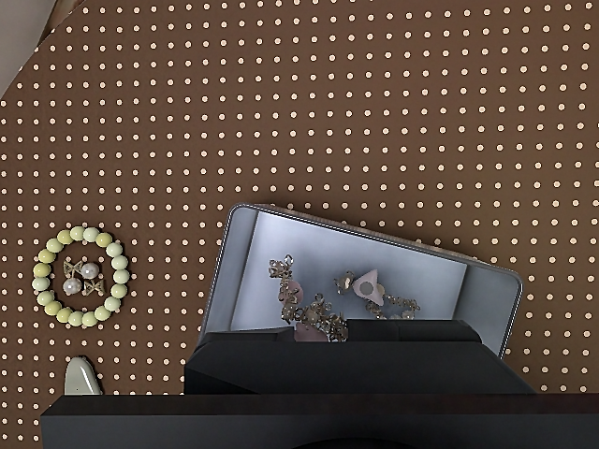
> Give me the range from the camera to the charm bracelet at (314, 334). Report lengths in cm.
16.0 cm
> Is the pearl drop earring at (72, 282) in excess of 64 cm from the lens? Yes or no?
No
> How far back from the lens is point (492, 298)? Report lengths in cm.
20.6 cm
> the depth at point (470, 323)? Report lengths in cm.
22.5 cm
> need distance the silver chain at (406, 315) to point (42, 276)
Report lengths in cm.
25.1 cm
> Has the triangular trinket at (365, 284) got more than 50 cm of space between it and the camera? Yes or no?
No
